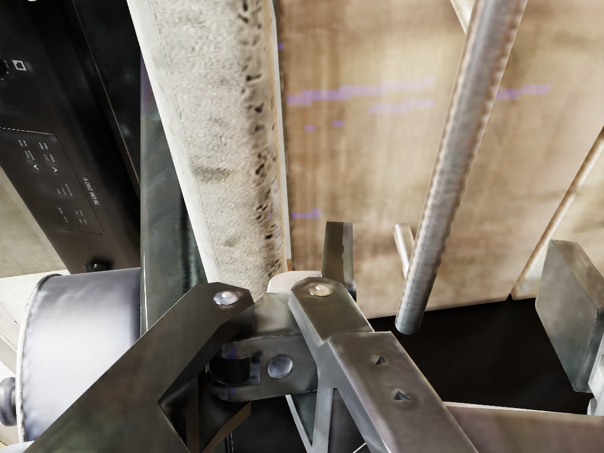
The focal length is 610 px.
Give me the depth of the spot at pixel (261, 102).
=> Looking through the camera, the spot at pixel (261, 102) is about 15.5cm away.
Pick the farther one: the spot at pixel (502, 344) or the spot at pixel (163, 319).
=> Between the spot at pixel (502, 344) and the spot at pixel (163, 319), the one lying at greater depth is the spot at pixel (502, 344).
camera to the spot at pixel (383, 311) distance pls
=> The spot at pixel (383, 311) has a depth from the camera of 35.5cm.
